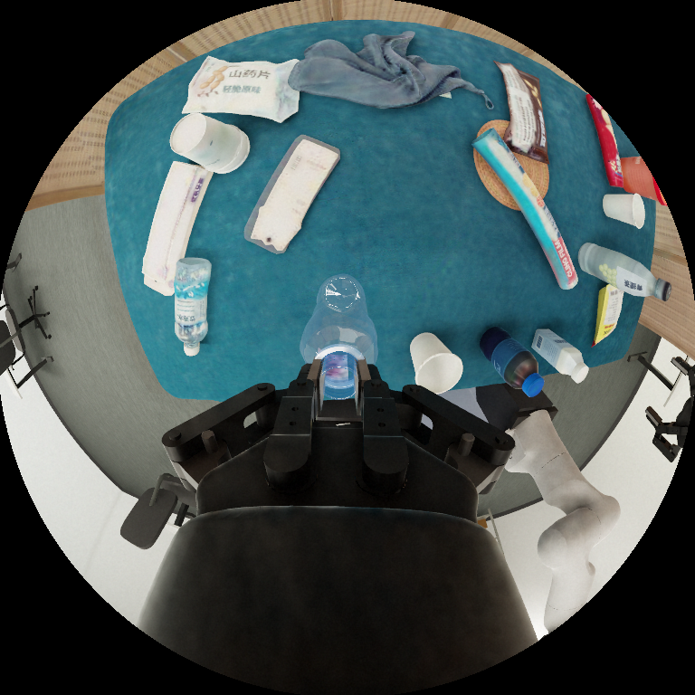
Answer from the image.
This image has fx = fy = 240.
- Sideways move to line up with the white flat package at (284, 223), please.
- left by 78 millimeters
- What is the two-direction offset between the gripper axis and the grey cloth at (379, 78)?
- right by 50 millimeters and up by 349 millimeters
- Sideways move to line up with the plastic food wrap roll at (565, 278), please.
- right by 391 millimeters
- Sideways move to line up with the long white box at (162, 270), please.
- left by 287 millimeters
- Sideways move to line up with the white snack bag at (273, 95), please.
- left by 89 millimeters
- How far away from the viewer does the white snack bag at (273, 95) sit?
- roughly 180 millimeters
